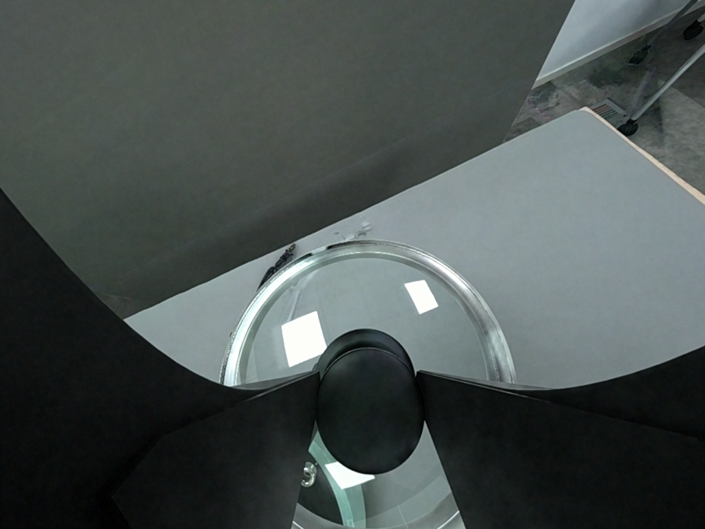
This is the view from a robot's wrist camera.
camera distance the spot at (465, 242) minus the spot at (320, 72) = -0.129 m
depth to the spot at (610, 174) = 0.352 m
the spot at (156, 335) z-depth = 0.460 m
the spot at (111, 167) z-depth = 0.520 m
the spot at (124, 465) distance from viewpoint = 0.018 m
